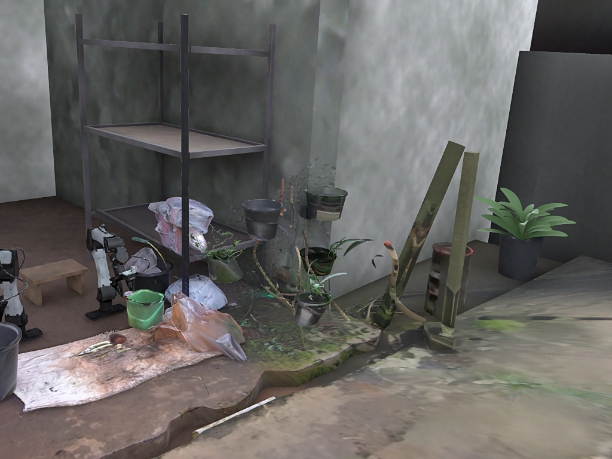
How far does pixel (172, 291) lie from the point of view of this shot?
3.08 meters

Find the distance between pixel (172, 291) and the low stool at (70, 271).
0.58 meters

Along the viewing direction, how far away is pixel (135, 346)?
2.70 meters

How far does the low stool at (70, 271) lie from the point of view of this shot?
3.14 meters

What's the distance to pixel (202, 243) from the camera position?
3.01 meters

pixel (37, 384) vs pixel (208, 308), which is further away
Pixel (208, 308)

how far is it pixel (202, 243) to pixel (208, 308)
0.39 meters

